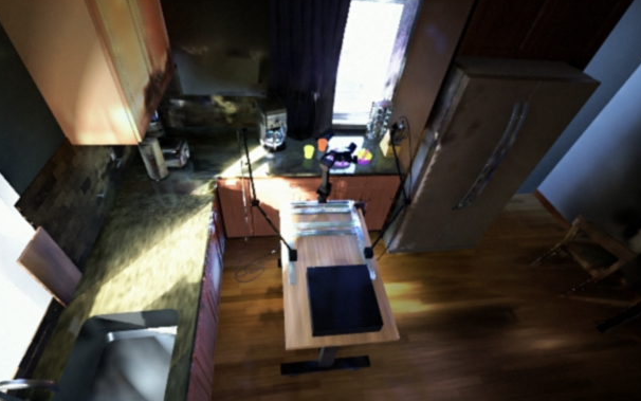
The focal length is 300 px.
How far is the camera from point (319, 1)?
1965mm

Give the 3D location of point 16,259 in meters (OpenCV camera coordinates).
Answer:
(-1.185, 0.230, 1.154)

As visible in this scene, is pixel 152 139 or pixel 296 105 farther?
pixel 296 105

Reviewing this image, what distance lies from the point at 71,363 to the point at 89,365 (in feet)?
0.474

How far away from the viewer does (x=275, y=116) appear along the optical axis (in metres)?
2.221

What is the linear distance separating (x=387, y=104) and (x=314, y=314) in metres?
1.784

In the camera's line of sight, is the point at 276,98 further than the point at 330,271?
Yes

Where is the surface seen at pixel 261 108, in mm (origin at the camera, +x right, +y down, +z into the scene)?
(-438, -692, 2235)

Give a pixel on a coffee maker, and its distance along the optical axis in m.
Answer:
(271, 111), 2.202 m

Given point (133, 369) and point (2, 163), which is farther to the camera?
point (133, 369)

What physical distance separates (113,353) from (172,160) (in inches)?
47.86

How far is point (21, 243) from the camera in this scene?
118.0 cm

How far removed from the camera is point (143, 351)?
150.7 centimetres

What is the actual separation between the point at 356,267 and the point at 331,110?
4.472ft

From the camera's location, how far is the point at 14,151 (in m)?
1.157

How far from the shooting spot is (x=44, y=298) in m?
1.298

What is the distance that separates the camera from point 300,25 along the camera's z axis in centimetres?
204.6

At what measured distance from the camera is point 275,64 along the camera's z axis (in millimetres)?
2214
